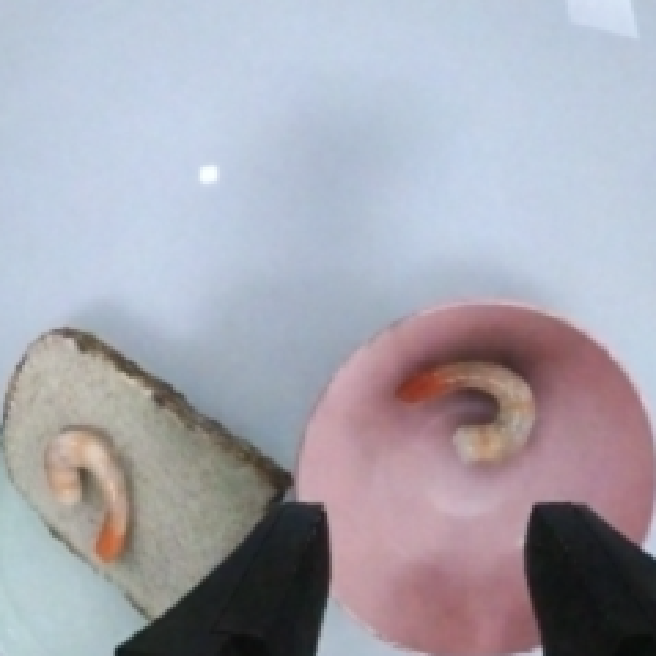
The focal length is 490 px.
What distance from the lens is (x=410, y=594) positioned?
172 mm

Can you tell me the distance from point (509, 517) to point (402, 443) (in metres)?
0.058

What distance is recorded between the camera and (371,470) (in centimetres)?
19.5

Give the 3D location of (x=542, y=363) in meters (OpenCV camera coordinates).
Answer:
(0.083, 0.012, 0.179)

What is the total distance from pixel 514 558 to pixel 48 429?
0.705 ft

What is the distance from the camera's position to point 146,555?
184mm

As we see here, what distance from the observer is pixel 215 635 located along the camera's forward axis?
61mm

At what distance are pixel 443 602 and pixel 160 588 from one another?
0.402 feet

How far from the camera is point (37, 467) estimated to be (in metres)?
0.198

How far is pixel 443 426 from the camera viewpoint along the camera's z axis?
19.8 cm

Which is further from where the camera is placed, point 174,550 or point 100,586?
point 100,586

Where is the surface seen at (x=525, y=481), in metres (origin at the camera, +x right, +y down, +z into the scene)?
(0.085, 0.065, 0.191)

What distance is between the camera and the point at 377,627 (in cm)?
14.8

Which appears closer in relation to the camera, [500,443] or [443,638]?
[443,638]

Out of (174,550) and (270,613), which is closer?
(270,613)

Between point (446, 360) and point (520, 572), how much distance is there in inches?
3.76

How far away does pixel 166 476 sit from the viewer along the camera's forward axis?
7.07 inches

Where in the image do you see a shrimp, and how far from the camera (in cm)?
(506,424), 18.2 cm
